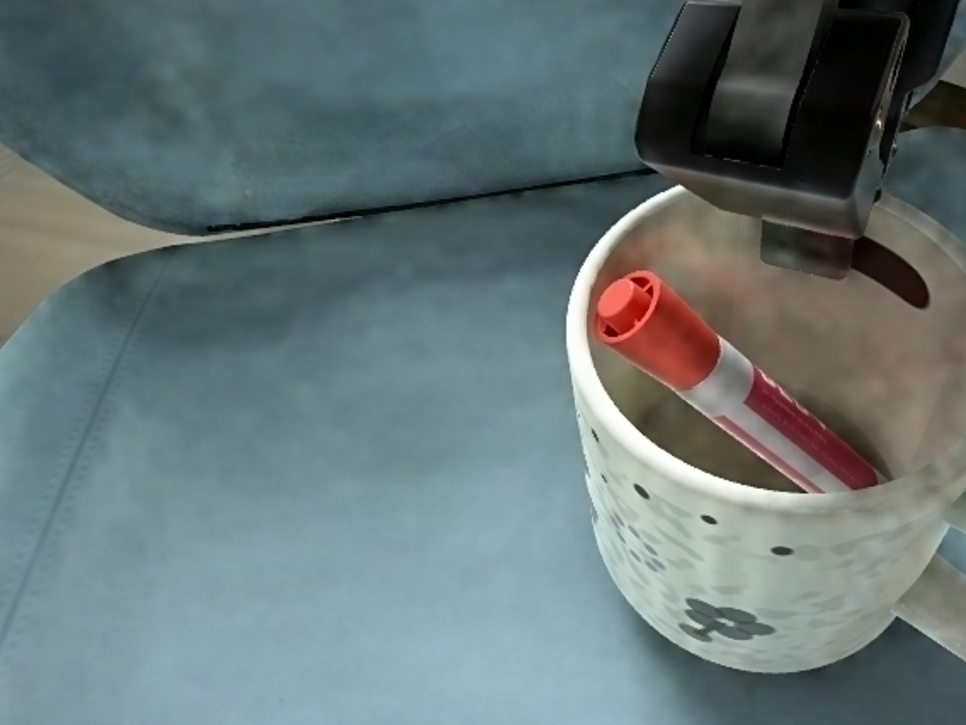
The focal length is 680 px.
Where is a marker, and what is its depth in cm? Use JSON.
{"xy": [810, 446], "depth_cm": 17.2}
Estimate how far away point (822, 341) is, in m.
0.20
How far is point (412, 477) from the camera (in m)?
0.26
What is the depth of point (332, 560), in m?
0.24
